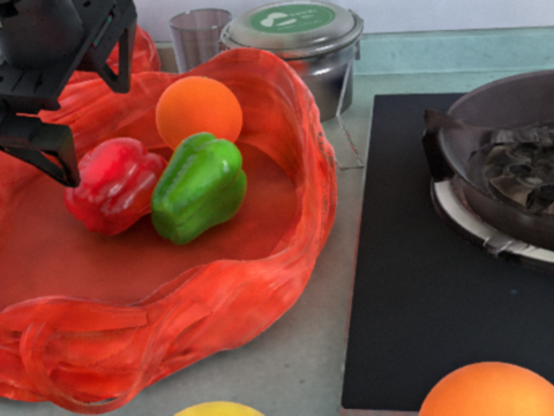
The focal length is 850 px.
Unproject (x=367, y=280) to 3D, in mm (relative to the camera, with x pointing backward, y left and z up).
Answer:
(-592, -63, -50)

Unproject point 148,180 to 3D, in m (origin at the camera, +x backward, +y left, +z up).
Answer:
(-0.678, 0.103, 0.022)

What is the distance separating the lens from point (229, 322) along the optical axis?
531 mm

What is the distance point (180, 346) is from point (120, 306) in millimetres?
48

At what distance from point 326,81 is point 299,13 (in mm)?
84

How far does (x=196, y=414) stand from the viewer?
1.359ft

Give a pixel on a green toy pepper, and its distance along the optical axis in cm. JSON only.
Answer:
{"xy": [219, 184], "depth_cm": 64.4}

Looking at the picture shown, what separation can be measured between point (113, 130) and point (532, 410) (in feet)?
1.743

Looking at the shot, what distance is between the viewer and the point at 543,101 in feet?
2.401

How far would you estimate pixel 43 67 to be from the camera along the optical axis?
1.837 ft

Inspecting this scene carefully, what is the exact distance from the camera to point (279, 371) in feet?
1.760

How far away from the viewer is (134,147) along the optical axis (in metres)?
0.687

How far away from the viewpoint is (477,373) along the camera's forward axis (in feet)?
1.368

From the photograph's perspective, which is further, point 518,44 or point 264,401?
point 518,44

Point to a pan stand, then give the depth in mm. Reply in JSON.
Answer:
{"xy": [521, 93], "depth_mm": 728}

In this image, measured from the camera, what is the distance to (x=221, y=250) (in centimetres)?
65.7

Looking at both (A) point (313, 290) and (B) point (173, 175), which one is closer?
(A) point (313, 290)

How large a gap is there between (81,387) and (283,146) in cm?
32.8

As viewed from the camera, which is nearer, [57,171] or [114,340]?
[114,340]
